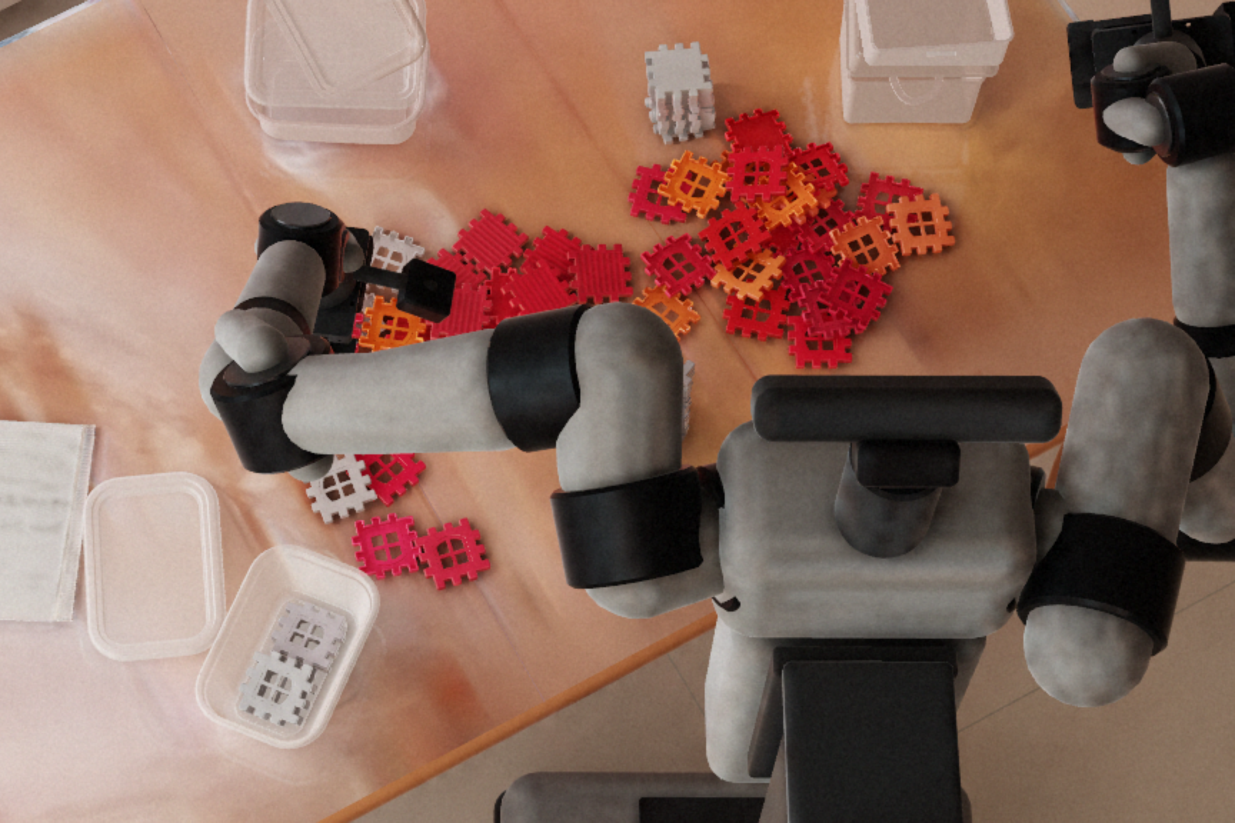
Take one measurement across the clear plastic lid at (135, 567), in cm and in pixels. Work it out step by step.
Real size ≈ 11.4 cm
Edge pixels: (84, 571), (222, 561)
Size in the image = √((222 - 84)² + (571 - 561)²) = 138 px
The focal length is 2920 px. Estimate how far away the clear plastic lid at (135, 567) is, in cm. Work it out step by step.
Depth = focal length · real size / size in the image = 2920 · 11.4 / 138 = 241.2 cm
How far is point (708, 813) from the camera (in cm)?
289.9
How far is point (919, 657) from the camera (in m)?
1.899
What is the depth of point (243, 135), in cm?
260.1
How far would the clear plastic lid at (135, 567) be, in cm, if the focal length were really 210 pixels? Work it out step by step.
Depth = focal length · real size / size in the image = 210 · 11.4 / 138 = 17.3 cm
